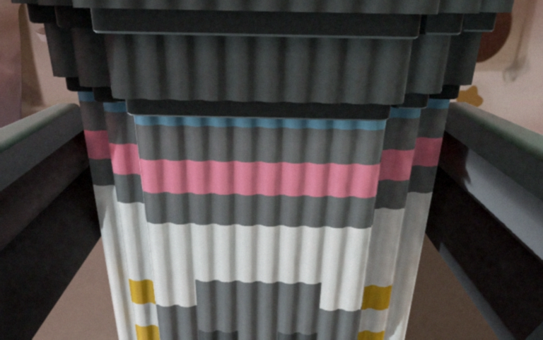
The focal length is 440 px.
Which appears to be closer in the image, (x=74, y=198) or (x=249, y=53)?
(x=249, y=53)

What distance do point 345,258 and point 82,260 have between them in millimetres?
45

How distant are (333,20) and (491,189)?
0.036m

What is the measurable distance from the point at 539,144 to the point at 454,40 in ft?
0.068

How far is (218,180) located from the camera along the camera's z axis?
0.062 metres

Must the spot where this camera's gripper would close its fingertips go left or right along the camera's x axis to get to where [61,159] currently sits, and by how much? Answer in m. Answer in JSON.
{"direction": "left", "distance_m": 0.031}

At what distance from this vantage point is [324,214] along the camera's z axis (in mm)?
64

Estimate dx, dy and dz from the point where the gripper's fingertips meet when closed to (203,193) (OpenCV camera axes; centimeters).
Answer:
(-0.8, 1.0, -4.0)

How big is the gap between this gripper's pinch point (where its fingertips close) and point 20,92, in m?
0.212

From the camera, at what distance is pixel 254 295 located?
70mm

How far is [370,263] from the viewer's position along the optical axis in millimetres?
75

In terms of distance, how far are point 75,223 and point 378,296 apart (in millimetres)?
55

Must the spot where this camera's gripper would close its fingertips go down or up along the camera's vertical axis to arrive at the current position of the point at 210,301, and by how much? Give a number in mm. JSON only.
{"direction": "down", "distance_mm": 27}

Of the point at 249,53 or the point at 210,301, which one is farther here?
the point at 210,301

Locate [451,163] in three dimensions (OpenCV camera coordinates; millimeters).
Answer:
(32, -1, 77)

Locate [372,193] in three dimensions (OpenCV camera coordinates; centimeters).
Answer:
(1.4, 0.3, 6.3)

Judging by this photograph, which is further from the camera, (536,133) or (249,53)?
(536,133)

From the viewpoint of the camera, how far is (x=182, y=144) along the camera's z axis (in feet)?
0.199

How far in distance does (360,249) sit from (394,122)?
0.020 metres

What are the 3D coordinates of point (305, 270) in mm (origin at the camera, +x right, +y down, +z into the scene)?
(5, 16, 68)

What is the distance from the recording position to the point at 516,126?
7.5 centimetres

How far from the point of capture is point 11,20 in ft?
0.728

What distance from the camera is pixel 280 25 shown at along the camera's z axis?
0.042 meters

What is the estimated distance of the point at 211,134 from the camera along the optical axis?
6.0 centimetres

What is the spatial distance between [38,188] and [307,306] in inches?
1.73
